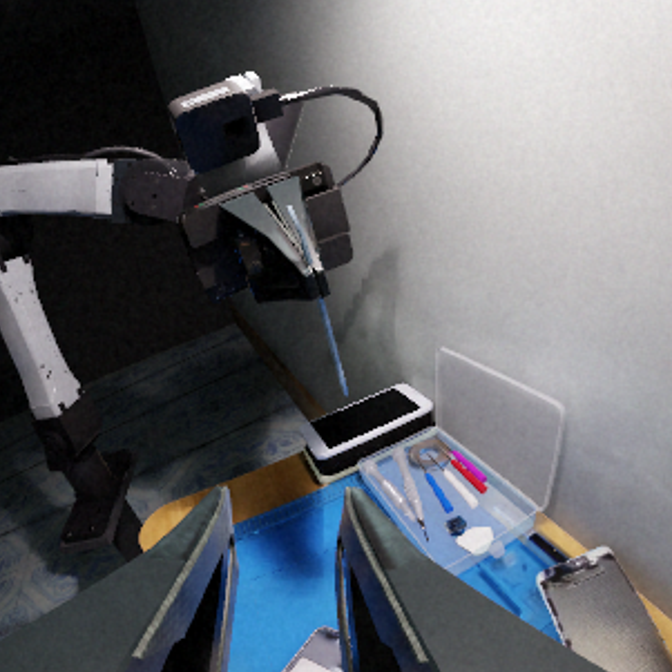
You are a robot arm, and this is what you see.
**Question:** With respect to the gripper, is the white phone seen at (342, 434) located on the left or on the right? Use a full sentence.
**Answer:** In this image, the white phone seen at (342, 434) sits on the gripper's right.

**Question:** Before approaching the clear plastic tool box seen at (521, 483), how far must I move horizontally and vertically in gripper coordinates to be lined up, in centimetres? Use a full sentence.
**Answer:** To line the gripper up with the clear plastic tool box seen at (521, 483) in its own frame, it should move 21.0 centimeters right and 15.5 centimeters down.

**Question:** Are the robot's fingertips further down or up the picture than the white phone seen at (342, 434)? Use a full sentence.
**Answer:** The robot's fingertips are further down in the picture.

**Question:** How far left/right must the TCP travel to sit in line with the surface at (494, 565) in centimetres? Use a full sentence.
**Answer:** Lining my fingers up with the surface at (494, 565) takes a sideways move of 16.8 centimeters right.

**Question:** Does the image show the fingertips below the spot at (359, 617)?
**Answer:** No.

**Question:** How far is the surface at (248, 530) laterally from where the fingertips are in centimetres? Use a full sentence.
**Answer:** Relative to the jaws, the side-to-side position of the surface at (248, 530) is 4.4 centimeters left.

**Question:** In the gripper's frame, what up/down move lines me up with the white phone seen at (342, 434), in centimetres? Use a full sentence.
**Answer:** For the arm to point straight at the white phone seen at (342, 434), its up/down shift in gripper coordinates is 18.1 centimeters down.

